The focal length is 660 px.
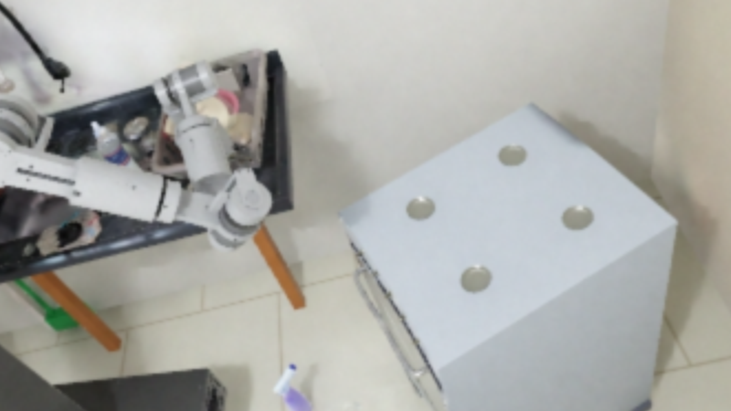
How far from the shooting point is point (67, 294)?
2.238 meters

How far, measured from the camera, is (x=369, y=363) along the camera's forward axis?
2.209 meters

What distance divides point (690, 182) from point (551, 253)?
0.993 meters

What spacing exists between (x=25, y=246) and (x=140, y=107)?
51.9cm

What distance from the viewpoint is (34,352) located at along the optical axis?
8.508 ft

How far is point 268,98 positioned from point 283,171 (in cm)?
33.9

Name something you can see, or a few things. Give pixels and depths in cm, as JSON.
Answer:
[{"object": "dirty cloth", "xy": [87, 219], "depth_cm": 165.9}]

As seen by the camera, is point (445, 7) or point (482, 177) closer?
point (482, 177)

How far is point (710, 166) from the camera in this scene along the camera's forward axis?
1.905m

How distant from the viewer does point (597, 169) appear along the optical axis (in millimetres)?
1454

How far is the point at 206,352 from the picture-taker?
2.395 m

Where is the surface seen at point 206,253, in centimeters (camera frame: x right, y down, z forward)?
(-60.9, 17.8, 247.2)

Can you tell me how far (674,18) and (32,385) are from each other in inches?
75.62

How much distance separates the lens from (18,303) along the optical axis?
2575 millimetres

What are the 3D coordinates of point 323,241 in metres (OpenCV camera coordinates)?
(-0.165, 0.137, 2.498)

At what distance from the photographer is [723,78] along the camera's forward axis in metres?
1.690
